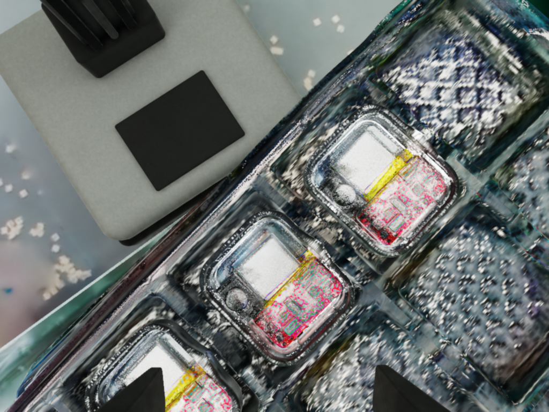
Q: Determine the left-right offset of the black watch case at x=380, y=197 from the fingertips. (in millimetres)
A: It's 38 mm right.
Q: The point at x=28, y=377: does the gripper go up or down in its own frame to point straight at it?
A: Go down.
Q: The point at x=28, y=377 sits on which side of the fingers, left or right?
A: Easy: left.
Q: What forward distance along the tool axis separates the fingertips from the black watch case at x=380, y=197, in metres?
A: 0.040 m ahead.
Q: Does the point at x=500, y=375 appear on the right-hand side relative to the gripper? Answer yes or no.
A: yes
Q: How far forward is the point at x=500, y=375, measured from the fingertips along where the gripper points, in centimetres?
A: I'd say 2.1 cm.
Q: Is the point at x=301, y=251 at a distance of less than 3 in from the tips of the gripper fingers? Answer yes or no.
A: yes
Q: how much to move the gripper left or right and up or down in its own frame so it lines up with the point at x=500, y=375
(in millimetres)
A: You'd move 78 mm right and 17 mm down.
